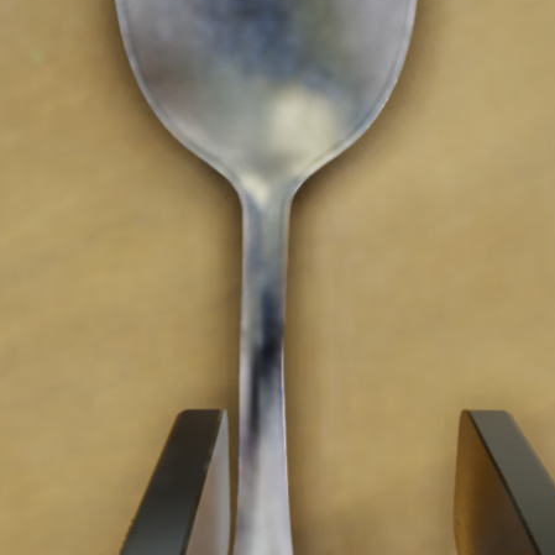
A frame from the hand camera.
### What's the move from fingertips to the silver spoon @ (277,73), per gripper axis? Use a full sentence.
I can touch the silver spoon @ (277,73) with my fingertips by moving 0.01 m to the left, 0.06 m up and 0.02 m forward.

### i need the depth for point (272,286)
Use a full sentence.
Point (272,286) has a depth from the camera of 0.09 m.

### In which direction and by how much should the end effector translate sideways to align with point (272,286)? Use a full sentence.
The lateral offset of point (272,286) from the gripper fingertips is 0.01 m to the left.

